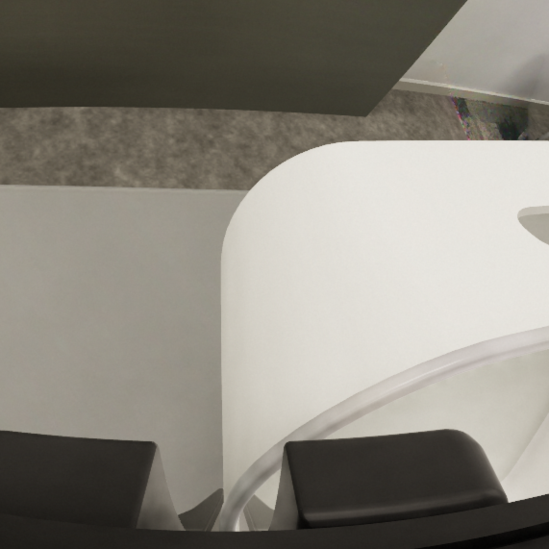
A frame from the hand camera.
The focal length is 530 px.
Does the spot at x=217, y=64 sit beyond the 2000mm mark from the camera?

no

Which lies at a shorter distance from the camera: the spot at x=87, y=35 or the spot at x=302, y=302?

the spot at x=302, y=302

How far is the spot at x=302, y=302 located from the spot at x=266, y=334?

approx. 9mm

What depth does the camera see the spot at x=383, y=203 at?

approx. 110mm

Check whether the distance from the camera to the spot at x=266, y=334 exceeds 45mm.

yes

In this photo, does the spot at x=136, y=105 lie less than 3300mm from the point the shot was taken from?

yes

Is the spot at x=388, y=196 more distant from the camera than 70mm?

yes

